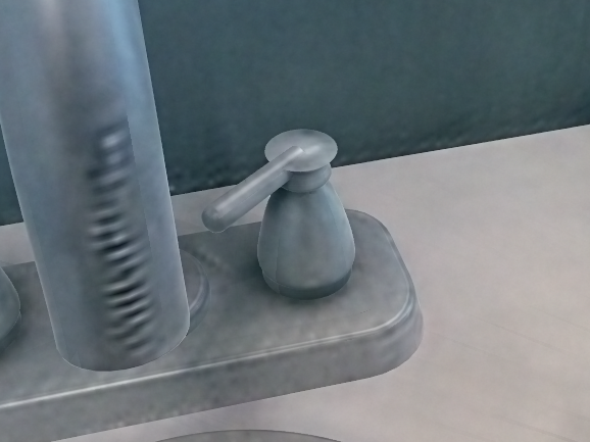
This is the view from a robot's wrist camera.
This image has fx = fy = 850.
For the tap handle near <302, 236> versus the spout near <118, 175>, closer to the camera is the spout.
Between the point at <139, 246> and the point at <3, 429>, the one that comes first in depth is the point at <139, 246>.
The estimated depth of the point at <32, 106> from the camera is 100 mm.
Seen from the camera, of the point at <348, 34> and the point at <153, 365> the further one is the point at <348, 34>.
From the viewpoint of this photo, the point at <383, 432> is 223 mm away.
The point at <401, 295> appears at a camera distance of 241 mm.
